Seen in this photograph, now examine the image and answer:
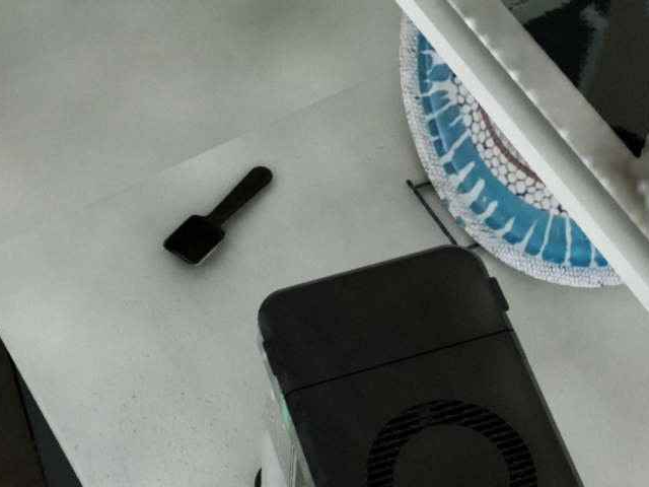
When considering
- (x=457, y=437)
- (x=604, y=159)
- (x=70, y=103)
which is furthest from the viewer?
(x=70, y=103)

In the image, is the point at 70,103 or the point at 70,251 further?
the point at 70,103

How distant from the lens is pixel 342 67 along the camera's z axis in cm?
162.4

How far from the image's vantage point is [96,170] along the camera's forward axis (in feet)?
5.045

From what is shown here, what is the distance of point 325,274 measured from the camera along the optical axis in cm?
148.3

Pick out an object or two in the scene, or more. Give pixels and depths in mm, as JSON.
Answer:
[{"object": "black coffee scoop", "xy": [194, 237], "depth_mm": 1496}, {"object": "wire plate stand", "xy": [438, 221], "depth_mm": 1485}]

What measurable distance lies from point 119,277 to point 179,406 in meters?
0.153

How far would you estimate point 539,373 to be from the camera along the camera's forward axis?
1.434m

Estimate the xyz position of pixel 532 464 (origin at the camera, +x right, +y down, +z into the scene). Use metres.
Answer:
(0.143, 0.152, 1.038)

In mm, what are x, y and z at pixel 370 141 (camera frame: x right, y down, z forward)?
(48, -106, 1572)

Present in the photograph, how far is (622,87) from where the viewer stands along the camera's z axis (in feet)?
2.732

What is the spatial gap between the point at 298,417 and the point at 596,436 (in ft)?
1.542

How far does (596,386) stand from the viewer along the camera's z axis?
143.0 cm

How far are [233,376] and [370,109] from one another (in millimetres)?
347

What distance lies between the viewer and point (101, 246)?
1.490 meters

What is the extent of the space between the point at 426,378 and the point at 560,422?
0.405 meters

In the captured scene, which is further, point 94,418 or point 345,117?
point 345,117

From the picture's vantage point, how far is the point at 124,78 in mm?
1603
